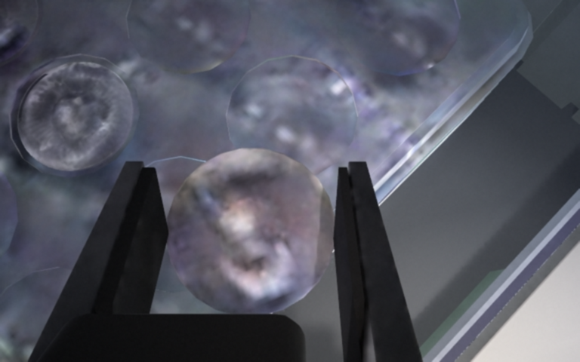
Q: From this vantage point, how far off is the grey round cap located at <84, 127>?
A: 20.6 cm
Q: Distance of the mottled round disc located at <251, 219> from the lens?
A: 14.0 cm
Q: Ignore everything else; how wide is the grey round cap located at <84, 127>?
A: 4.5 cm
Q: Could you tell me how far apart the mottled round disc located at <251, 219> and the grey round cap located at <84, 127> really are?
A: 10.0 cm
